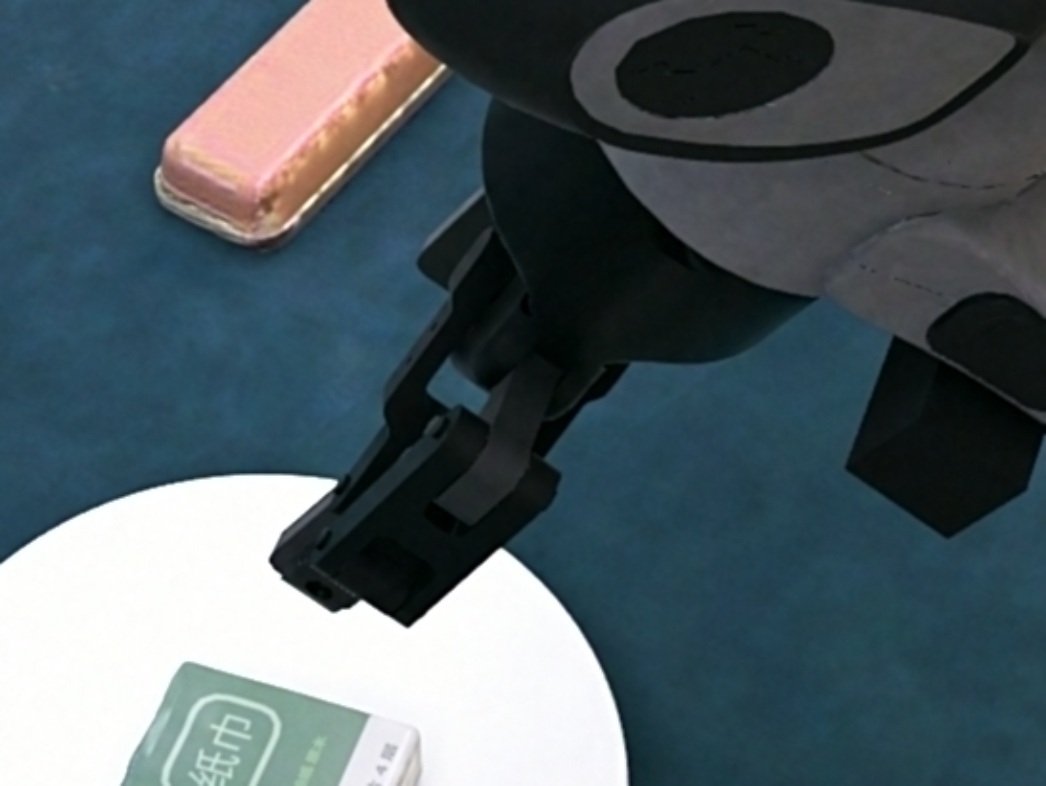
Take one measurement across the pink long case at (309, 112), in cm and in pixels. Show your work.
True size ~ 4.7 cm
Edges: (254, 55), (352, 157)
Size in the image = sqrt((352 - 254)**2 + (157 - 55)**2) = 141 px
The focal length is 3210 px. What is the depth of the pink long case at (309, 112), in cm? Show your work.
Depth = focal length * true size / size in the image = 3210 * 4.7 / 141 = 107.0 cm
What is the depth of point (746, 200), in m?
0.569
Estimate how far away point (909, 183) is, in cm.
55.4
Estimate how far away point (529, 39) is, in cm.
46.5
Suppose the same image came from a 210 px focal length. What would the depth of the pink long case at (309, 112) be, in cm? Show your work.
Depth = focal length * true size / size in the image = 210 * 4.7 / 141 = 7.0 cm
